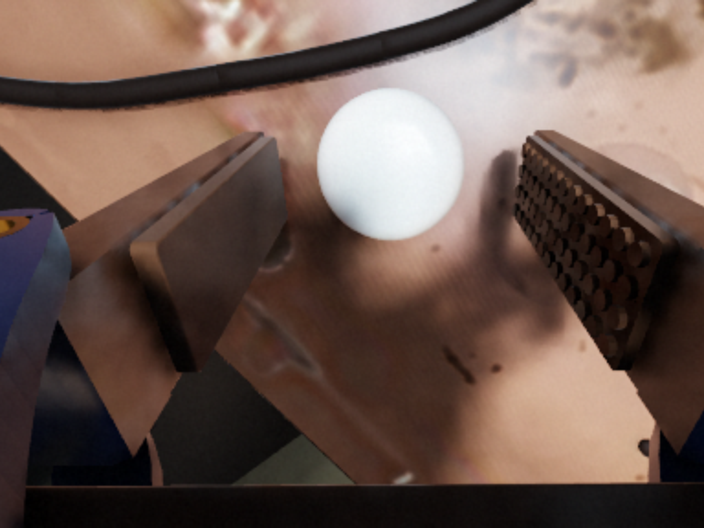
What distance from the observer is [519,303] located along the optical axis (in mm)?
119

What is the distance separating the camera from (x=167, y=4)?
0.11 meters

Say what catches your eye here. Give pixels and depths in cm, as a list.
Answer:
- black power cord (461,19): 9.4 cm
- white knob (374,153): 9.4 cm

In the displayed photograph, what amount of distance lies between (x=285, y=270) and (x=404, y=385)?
55mm

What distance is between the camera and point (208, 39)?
10.8cm

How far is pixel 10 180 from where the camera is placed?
45.1 centimetres

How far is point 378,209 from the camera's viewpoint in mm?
98

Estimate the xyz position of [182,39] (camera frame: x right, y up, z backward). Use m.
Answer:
(-0.043, 0.058, -0.109)

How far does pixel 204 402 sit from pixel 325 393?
16.81 inches

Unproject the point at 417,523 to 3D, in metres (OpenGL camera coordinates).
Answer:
(0.003, -0.012, -0.018)

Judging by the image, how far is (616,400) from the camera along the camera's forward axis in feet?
0.41

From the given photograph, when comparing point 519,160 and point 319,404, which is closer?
point 519,160

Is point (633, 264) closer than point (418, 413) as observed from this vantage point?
Yes

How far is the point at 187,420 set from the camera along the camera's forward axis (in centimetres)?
51.8

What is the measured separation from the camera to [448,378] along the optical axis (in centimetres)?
12.9

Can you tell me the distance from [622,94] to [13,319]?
0.421ft

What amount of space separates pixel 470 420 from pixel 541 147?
96 mm
